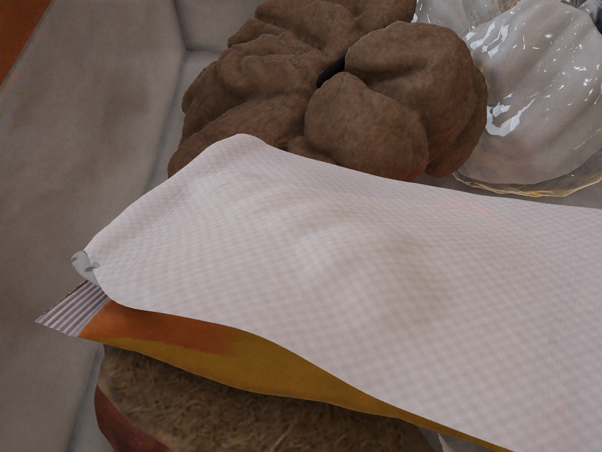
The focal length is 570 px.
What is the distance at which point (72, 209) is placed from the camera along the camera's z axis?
0.187 meters

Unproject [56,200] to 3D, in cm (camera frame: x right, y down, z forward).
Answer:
(-7.6, -0.8, 17.7)

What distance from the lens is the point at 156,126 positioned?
262 mm

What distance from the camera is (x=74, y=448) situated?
185 mm

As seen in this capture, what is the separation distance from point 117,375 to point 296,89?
0.112m

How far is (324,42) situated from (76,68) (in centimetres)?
8.8

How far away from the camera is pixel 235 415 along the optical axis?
0.471ft

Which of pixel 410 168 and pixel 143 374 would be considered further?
pixel 410 168

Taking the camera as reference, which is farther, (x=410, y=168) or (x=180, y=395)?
(x=410, y=168)

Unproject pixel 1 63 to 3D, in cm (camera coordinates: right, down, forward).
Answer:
(-7.9, -4.3, 14.9)

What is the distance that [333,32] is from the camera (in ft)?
0.679

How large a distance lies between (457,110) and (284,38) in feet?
0.247

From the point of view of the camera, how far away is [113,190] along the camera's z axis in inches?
8.51

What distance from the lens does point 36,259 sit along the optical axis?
16.7 cm

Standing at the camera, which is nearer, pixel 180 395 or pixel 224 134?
pixel 180 395

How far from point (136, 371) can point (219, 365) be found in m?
0.028

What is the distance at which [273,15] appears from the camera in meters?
0.236
